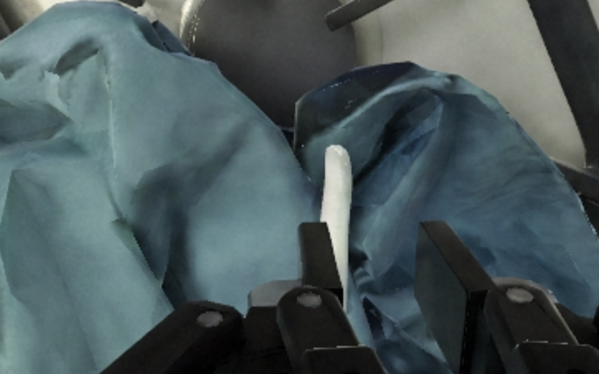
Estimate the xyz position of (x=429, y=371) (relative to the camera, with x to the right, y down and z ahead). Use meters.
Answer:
(0.047, 0.068, 0.253)

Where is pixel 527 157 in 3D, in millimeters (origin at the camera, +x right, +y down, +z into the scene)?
(80, -11, 244)

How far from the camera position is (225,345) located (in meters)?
0.11

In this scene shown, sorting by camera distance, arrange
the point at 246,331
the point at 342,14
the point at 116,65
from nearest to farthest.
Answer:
1. the point at 246,331
2. the point at 116,65
3. the point at 342,14

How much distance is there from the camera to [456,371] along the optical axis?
0.14m

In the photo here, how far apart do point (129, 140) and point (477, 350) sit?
0.316ft

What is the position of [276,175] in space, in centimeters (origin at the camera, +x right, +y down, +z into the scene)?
(-0.7, -0.3, 20.3)

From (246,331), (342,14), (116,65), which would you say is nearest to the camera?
(246,331)

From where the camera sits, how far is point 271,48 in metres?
0.26

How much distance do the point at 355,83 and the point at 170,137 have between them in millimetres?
70

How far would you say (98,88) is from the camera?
17.7 cm

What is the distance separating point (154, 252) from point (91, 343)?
3.0cm

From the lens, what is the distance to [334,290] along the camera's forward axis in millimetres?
134

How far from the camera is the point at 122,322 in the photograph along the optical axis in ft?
0.59

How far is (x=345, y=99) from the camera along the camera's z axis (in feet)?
0.71

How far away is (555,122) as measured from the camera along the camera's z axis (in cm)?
28.6

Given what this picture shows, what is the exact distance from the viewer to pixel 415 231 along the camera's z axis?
0.833 ft

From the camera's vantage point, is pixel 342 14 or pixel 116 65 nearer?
pixel 116 65

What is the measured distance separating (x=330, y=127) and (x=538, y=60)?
0.11 meters

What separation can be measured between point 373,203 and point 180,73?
7.8cm

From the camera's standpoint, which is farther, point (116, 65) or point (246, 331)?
point (116, 65)

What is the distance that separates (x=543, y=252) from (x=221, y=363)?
19.1 cm
